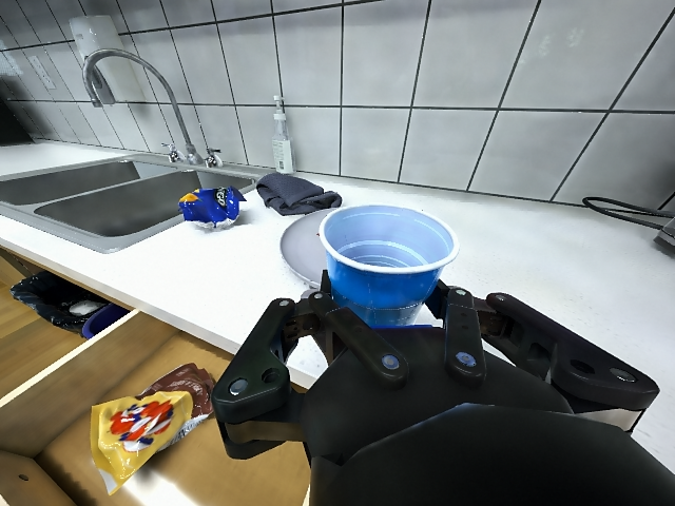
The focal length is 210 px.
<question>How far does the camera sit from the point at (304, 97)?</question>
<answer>25 in</answer>
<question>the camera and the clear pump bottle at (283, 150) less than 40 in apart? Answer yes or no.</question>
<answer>yes</answer>
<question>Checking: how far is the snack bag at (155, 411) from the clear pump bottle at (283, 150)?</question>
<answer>27 in</answer>
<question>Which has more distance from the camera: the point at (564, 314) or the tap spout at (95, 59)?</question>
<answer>the tap spout at (95, 59)</answer>
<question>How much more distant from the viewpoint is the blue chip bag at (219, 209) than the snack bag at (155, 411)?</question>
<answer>5 in</answer>
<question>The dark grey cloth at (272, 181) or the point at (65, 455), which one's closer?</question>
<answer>the point at (65, 455)</answer>
